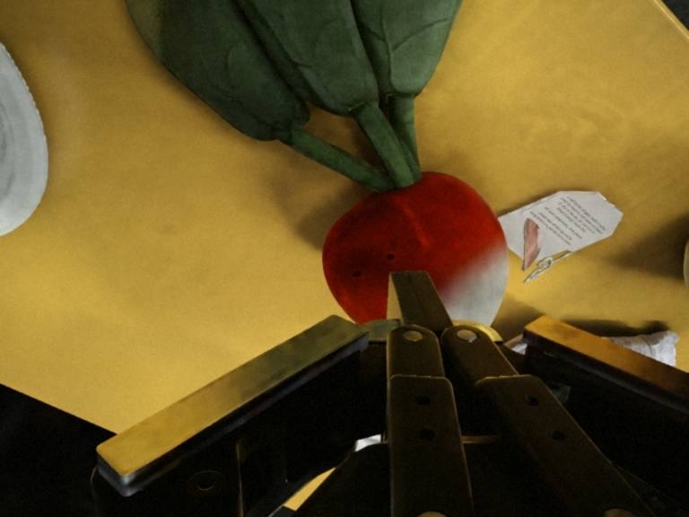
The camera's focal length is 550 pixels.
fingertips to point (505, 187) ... 10 centimetres
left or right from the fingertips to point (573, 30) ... right
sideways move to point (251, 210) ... left: 6 centimetres
